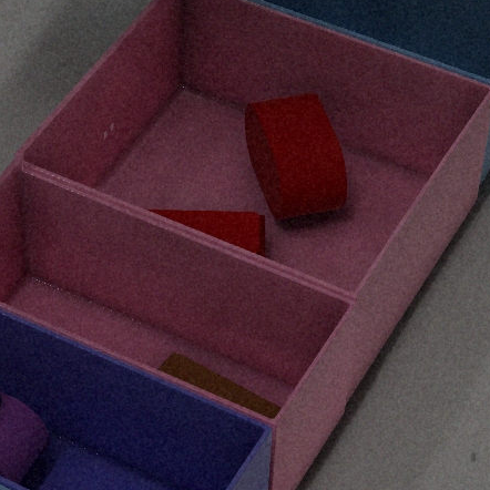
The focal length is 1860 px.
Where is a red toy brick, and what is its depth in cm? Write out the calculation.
Location: (300, 177)
Endpoints: (285, 96), (306, 214)
Size in pixels = √((306 - 285)² + (214 - 96)²) = 120 px
Actual size ≈ 5.9 cm
Distance = focal length · actual size / size in pixels = 1860 · 5.9 / 120 = 91.5 cm
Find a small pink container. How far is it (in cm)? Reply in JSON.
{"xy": [293, 351], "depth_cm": 80.6}
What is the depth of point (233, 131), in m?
0.934
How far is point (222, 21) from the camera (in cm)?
91.1
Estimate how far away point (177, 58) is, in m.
0.938
